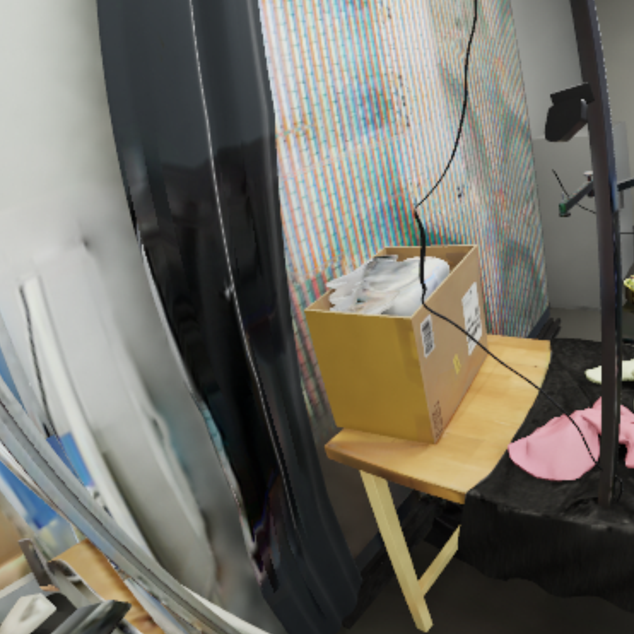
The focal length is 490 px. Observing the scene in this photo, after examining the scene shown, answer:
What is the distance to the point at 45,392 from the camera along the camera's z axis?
921 millimetres

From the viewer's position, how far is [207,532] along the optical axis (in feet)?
4.021

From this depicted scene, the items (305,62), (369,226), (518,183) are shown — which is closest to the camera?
(305,62)

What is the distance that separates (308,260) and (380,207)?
1.184 ft

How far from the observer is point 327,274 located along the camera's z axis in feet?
4.592

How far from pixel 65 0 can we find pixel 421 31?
1.316 metres

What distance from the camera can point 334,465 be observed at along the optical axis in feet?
4.911

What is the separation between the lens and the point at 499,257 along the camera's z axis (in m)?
2.260

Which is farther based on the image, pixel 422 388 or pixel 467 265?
pixel 467 265

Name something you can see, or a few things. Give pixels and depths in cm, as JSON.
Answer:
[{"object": "open cardboard box", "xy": [419, 356], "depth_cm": 92.7}, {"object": "long grey rail", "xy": [82, 515], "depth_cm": 48.0}]

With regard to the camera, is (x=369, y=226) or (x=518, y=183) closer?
(x=369, y=226)

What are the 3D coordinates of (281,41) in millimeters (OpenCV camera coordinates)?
(-123, -710, 1154)

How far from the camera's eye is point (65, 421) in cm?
95.7

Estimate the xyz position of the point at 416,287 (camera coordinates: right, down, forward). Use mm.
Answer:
(213, -62, 1042)

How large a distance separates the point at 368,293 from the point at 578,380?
542 mm

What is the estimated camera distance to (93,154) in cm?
91.6

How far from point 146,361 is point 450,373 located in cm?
67.7

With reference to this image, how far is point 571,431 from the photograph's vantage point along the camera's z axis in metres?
0.819
